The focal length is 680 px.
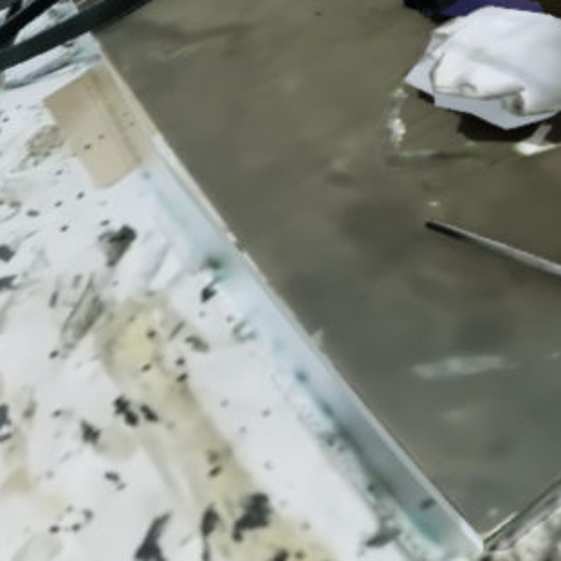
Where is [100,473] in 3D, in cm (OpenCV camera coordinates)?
(-7.7, 7.8, 26.7)

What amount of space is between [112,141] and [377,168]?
173 mm

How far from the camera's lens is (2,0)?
493 millimetres

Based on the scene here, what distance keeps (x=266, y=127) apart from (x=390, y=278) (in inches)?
4.44

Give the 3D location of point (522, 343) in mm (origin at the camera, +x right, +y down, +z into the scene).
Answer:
(86, 23, 230)

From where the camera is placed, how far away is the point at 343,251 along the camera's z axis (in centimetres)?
27.3

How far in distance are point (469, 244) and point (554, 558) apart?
0.12 metres

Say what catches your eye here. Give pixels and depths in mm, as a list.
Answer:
- white crumpled tissue (491, 65): 268 mm

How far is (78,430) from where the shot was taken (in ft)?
0.92

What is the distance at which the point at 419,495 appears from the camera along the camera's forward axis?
0.23 m

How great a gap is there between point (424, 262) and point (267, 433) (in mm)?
91

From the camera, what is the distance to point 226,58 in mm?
371

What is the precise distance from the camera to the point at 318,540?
23.0cm

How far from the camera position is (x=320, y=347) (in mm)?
251

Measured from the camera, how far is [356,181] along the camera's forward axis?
293mm
